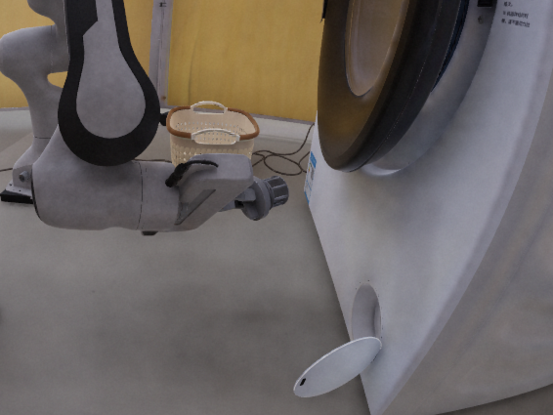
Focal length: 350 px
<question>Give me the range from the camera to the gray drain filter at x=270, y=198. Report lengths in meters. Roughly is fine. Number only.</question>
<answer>0.50</answer>
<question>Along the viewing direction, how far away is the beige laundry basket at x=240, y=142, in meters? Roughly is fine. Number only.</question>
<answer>0.80</answer>
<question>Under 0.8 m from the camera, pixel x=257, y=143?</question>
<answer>No</answer>
